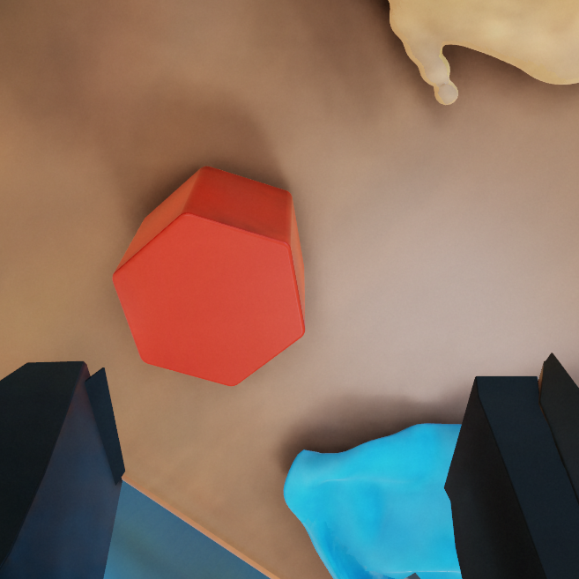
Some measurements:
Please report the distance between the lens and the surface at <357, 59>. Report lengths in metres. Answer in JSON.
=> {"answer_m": 0.124}
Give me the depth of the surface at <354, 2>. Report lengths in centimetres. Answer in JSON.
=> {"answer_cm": 11.9}
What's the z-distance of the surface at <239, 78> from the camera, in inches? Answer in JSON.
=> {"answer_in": 4.9}
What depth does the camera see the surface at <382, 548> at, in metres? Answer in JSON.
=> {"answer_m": 0.163}
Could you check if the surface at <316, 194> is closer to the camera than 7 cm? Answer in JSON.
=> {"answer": false}
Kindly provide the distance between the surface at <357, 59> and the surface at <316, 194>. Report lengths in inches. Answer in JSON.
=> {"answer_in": 1.1}
